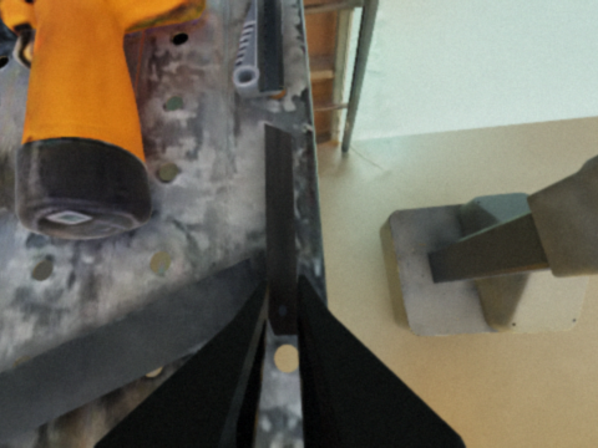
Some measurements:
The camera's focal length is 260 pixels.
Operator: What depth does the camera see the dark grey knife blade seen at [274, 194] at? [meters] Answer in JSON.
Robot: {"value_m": 0.126}
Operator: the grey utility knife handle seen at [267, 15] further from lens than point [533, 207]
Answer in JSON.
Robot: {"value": false}
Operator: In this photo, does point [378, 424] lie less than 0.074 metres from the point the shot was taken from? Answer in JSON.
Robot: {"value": true}
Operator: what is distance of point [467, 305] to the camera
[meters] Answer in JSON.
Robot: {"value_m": 1.016}
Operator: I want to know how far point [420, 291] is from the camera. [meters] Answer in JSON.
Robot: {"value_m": 1.042}
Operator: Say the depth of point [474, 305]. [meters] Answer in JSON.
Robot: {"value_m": 1.015}
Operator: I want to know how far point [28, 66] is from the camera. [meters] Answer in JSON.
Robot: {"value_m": 0.156}
